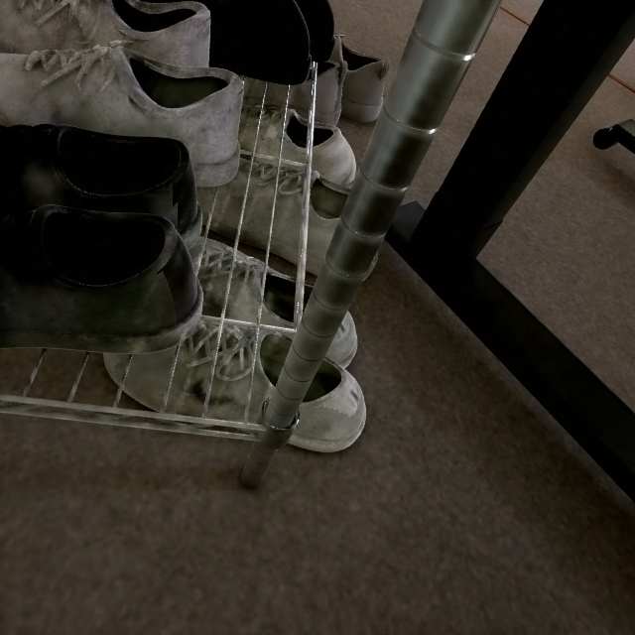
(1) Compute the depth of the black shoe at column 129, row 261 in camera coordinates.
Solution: The black shoe at column 129, row 261 is at a depth of 37.2 cm.
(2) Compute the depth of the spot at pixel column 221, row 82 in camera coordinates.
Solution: The spot at pixel column 221, row 82 is at a depth of 46.4 cm.
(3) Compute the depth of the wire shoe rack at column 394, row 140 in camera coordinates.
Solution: The wire shoe rack at column 394, row 140 is at a depth of 16.4 cm.
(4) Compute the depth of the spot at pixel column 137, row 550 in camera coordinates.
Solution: The spot at pixel column 137, row 550 is at a depth of 41.7 cm.
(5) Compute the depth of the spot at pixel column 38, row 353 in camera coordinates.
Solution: The spot at pixel column 38, row 353 is at a depth of 49.9 cm.
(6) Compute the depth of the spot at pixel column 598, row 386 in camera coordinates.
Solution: The spot at pixel column 598, row 386 is at a depth of 58.6 cm.
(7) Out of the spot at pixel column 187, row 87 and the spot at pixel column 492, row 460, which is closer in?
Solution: Of the spot at pixel column 187, row 87 and the spot at pixel column 492, row 460, the lower depth value goes to the spot at pixel column 187, row 87.
